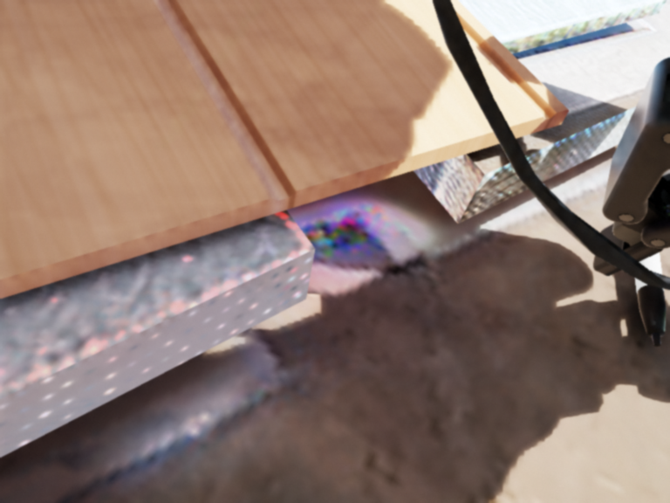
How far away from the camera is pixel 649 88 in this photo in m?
0.190

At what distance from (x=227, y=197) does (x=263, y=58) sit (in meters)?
0.061

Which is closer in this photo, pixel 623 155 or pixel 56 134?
pixel 56 134

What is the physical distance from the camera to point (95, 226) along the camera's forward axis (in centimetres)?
14.9

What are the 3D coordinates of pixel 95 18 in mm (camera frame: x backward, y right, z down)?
(-196, -77, -75)

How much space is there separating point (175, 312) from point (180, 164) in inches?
1.61

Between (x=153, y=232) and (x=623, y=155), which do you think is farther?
(x=623, y=155)

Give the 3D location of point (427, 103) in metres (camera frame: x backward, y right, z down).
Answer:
(-0.196, 0.029, -0.047)

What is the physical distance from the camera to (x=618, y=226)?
0.239 m

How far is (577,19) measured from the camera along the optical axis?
254 mm

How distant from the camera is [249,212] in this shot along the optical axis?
16.3 cm

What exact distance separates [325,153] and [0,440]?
11.0 cm

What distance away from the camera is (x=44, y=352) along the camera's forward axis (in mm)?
140

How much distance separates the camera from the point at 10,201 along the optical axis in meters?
0.150

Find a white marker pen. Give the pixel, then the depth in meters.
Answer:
(651, 319), 0.260 meters

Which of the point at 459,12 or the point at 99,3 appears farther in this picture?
the point at 459,12

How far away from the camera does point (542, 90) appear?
20.9cm

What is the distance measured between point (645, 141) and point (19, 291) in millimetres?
178
